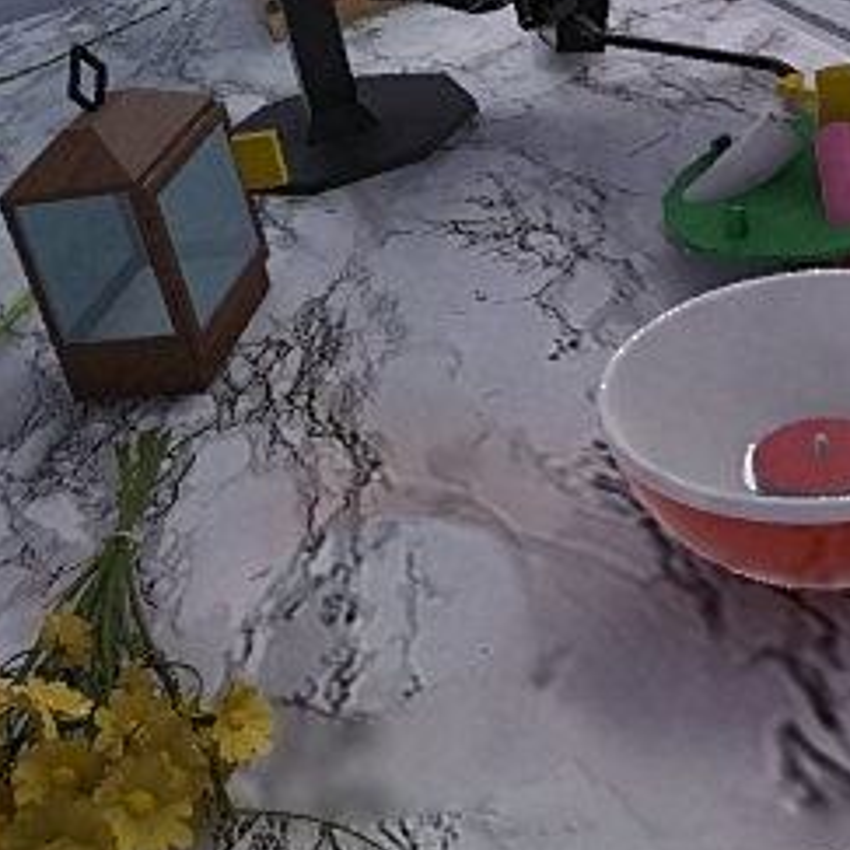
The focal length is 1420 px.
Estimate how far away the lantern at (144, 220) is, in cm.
59.7
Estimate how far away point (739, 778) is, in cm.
34.1
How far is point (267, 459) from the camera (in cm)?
52.3
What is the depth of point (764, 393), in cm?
44.1
